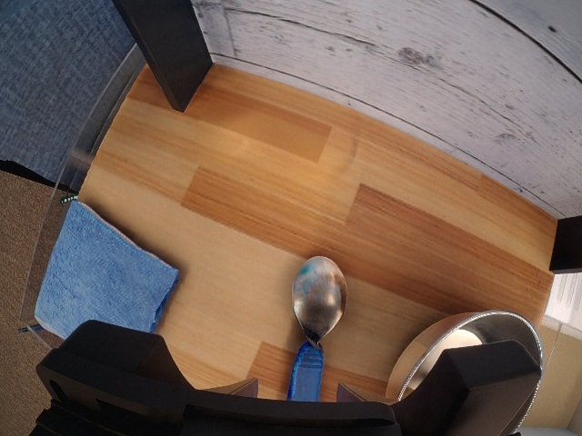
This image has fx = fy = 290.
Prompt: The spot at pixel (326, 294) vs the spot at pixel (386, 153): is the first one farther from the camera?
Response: no

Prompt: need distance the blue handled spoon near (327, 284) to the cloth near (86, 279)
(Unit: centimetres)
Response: around 16.1 centimeters

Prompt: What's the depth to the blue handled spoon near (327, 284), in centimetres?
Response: around 16.2 centimeters

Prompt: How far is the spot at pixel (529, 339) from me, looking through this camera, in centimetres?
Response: around 13.5 centimeters

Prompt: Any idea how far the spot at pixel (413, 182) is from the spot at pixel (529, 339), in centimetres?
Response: around 13.7 centimeters

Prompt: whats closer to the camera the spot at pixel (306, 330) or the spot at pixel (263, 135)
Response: the spot at pixel (306, 330)

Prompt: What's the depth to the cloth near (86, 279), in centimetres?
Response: around 16.5 centimeters

